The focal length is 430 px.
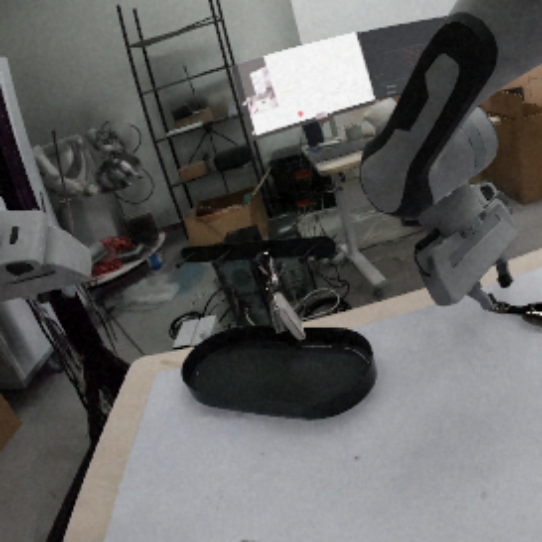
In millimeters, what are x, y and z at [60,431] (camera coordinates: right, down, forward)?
(-918, 713, 1619)

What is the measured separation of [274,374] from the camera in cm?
61.0

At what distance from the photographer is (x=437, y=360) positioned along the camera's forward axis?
1.720 ft

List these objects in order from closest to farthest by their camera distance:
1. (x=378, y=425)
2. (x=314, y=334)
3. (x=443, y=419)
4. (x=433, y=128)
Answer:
(x=433, y=128) < (x=443, y=419) < (x=378, y=425) < (x=314, y=334)

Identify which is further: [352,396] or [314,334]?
[314,334]

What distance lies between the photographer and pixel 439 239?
20.49 inches

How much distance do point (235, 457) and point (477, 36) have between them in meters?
0.51

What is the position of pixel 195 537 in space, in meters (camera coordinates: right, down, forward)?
(-0.093, 0.290, 0.401)

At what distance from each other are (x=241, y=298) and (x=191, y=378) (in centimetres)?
120.4

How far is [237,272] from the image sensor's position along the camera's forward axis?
180.6 centimetres

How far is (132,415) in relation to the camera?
2.128ft

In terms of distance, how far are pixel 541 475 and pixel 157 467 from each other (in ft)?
1.45

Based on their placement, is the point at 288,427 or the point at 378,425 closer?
the point at 378,425

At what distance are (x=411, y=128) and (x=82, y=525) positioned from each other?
24.25 inches

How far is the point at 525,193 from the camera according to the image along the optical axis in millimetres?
2054

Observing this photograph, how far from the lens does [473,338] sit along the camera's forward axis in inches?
20.94

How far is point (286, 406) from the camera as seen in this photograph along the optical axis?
0.51 metres
